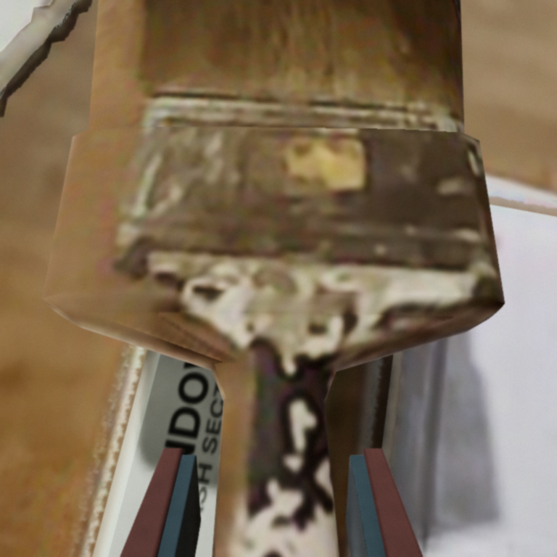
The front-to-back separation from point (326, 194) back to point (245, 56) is 2.4 centimeters.
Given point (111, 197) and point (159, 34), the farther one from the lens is point (159, 34).
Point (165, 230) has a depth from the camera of 13.6 centimeters.
